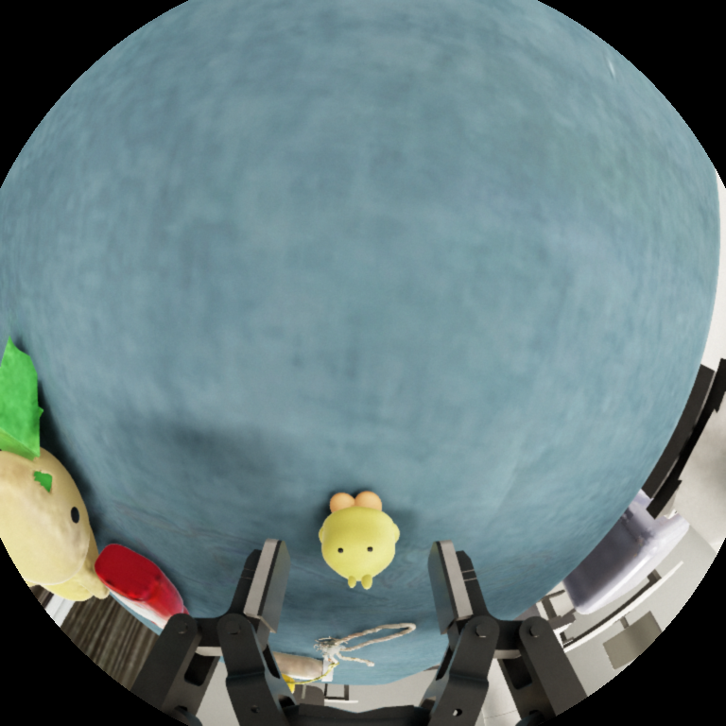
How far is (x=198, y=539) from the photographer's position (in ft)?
0.433

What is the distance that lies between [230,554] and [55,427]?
16.3cm

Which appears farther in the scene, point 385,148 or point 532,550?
point 532,550

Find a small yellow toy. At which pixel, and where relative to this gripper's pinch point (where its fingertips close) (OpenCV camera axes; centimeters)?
(344, 535), offset (-0.5, -1.4, -0.3)

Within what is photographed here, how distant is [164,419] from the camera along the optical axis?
4.01 inches

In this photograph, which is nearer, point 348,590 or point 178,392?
point 178,392

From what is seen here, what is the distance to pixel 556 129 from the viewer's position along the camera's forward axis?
0.204ft

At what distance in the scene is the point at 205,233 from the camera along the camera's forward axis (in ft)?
0.256

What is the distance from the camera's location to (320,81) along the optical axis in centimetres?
6.0

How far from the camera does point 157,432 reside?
10.5 centimetres

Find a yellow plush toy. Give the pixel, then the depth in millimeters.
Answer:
[77,495], 107 millimeters

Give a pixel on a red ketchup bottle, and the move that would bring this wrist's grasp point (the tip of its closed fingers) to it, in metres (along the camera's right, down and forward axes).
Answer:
(146, 579), offset (-0.179, 0.100, 0.033)

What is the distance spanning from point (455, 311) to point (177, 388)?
11.2 cm

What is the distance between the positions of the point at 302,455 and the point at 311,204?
9.2 centimetres

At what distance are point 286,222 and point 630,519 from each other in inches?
20.52

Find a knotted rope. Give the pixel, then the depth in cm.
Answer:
[329, 648], 18.8 cm

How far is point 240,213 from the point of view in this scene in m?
0.076

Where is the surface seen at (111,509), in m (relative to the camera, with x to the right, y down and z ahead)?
(-0.200, 0.117, 0.132)

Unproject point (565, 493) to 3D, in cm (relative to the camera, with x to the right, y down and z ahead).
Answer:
(12.0, 7.8, 12.1)

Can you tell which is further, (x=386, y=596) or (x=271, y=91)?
(x=386, y=596)

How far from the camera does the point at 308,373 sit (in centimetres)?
9.5
